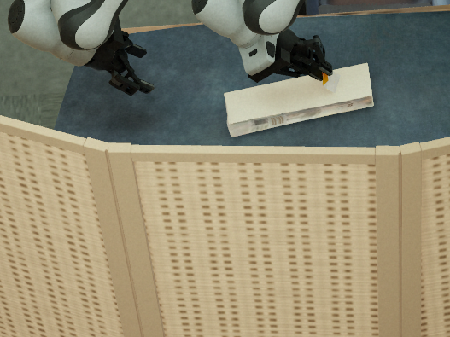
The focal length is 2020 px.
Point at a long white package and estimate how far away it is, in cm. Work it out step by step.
Position in the image: (291, 99)
Edges: (227, 115), (370, 83)
Span in pixels = √((370 − 227)² + (115 − 83)²) = 147 px
True span ≈ 29.5 cm
Depth = focal length × true span / span in pixels = 2020 × 29.5 / 147 = 405.4 cm
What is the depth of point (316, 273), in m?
3.141
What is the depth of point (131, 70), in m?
3.946
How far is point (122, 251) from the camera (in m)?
3.123
